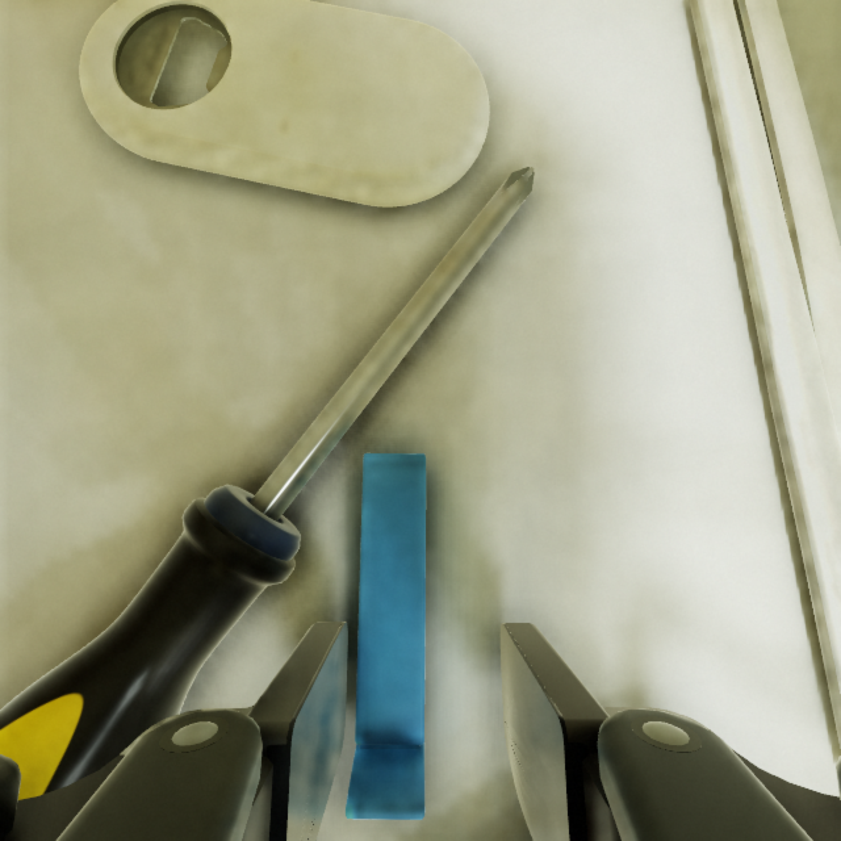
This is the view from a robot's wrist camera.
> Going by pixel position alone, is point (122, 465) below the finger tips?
no
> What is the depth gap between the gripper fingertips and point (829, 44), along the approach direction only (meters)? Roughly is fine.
around 0.01 m
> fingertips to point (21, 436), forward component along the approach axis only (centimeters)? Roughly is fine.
around 1 cm
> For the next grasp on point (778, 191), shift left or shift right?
right
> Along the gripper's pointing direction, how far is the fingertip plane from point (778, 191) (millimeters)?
around 7 mm
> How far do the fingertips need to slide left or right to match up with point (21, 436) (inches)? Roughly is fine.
left: 4 in
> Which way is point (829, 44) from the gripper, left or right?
right
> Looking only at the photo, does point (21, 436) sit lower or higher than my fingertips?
higher
